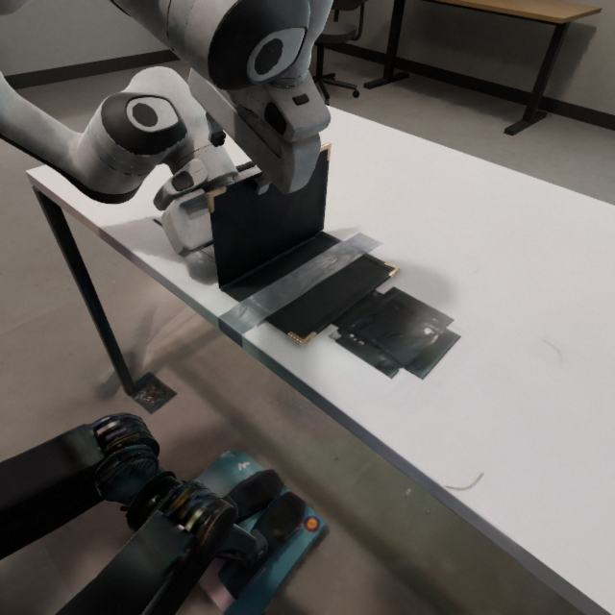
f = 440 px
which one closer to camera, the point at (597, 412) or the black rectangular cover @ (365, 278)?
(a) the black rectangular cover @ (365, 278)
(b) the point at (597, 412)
(b)
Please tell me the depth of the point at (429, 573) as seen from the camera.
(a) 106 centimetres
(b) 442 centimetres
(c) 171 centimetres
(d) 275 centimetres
(a)
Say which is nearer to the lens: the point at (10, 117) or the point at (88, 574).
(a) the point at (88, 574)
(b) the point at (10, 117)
(b)
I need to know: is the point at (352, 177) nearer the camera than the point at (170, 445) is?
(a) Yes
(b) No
(a)
